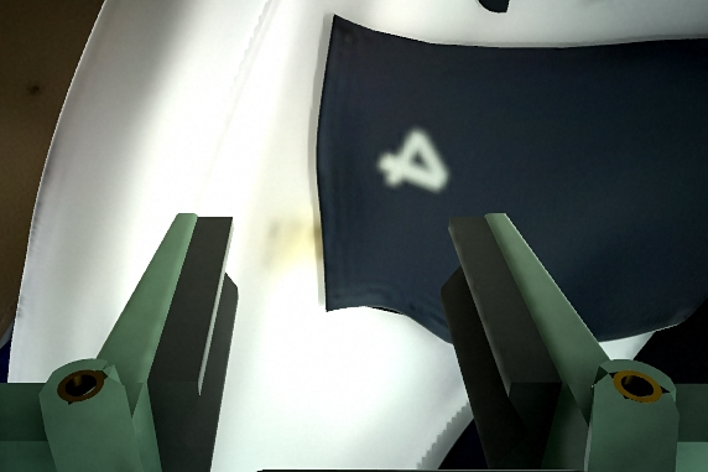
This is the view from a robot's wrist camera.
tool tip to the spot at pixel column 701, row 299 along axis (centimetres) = 12.6
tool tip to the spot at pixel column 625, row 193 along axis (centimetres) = 11.6
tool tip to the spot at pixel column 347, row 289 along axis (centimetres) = 9.4
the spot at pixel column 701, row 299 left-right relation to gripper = right
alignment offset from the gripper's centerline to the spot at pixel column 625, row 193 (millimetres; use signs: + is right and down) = (123, 45)
